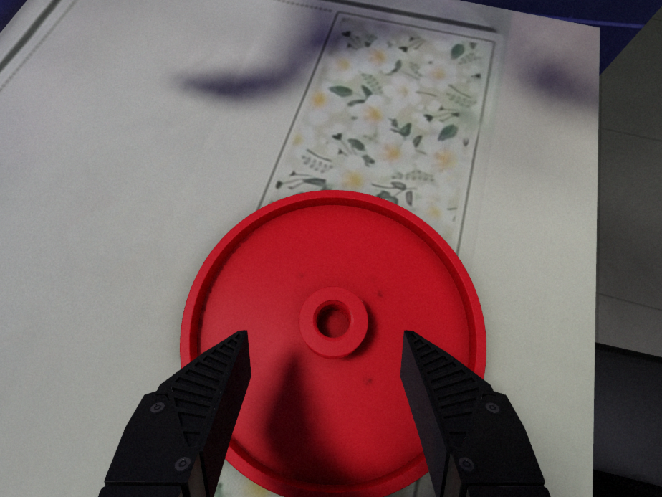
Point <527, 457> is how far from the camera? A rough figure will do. Roughly 11 centimeters.
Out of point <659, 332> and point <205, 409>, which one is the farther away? Point <659, 332>.
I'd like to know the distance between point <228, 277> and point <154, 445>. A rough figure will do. Roughly 15 centimeters.
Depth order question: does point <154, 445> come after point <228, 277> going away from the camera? No.
